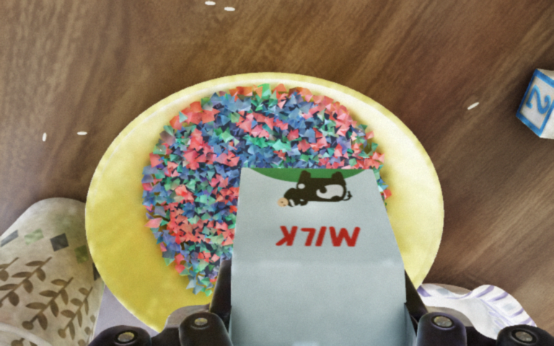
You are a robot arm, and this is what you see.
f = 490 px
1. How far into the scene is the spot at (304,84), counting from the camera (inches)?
Around 8.6 in.
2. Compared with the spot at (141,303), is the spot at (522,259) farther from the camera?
Yes.
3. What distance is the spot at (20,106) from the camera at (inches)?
Around 10.9 in.
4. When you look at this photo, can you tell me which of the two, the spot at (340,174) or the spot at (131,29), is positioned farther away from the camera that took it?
The spot at (131,29).
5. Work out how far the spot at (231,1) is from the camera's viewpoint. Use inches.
Around 9.9 in.
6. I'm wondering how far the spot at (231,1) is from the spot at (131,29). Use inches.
Around 2.2 in.
